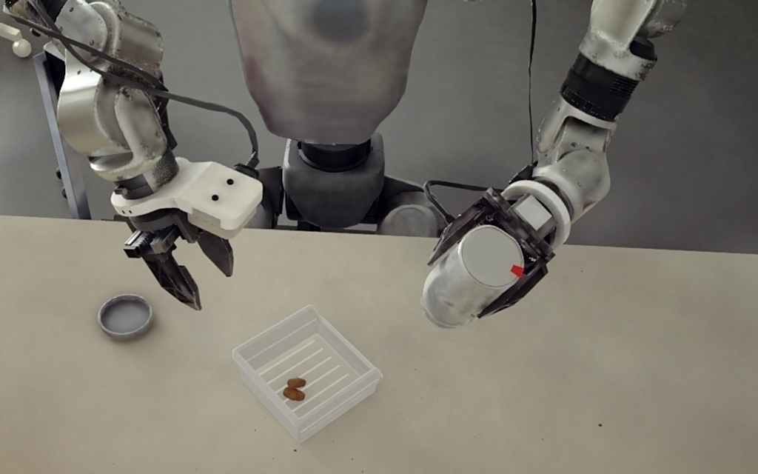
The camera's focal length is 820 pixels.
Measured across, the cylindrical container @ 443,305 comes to 5.0cm.
